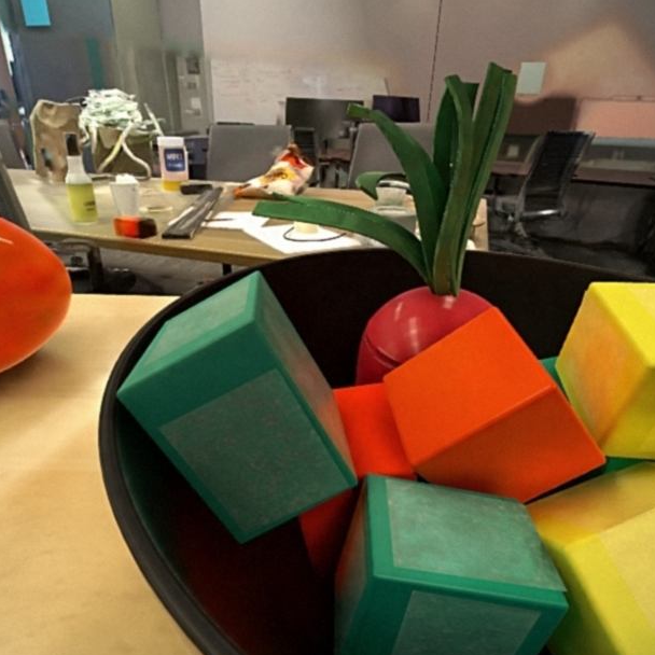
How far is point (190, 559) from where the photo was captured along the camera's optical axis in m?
0.083

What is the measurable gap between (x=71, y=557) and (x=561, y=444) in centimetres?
12.8

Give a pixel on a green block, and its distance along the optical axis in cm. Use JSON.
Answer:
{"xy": [281, 422], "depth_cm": 7.9}

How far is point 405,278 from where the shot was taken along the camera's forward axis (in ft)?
0.589

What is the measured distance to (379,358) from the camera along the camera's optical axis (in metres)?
0.133

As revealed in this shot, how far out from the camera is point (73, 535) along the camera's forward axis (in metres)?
0.128

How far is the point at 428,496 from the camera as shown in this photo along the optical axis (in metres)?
0.090

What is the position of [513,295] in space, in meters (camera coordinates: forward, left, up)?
(0.175, -0.073, 0.013)

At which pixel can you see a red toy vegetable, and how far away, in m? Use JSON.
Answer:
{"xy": [475, 138], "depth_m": 0.112}

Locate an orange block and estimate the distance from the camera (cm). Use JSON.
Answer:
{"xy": [473, 396], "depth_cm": 9.1}

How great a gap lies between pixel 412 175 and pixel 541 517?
0.090 meters

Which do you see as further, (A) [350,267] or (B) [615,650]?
(A) [350,267]

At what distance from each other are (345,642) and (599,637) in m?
0.043

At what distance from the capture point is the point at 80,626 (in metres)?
0.106

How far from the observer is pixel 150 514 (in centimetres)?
7.2

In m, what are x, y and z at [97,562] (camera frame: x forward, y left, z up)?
(0.121, 0.063, -0.064)

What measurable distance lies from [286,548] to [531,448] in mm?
69

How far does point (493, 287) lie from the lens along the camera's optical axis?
177 mm

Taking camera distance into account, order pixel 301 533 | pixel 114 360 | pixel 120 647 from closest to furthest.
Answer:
pixel 120 647, pixel 301 533, pixel 114 360

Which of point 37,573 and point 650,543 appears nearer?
point 650,543
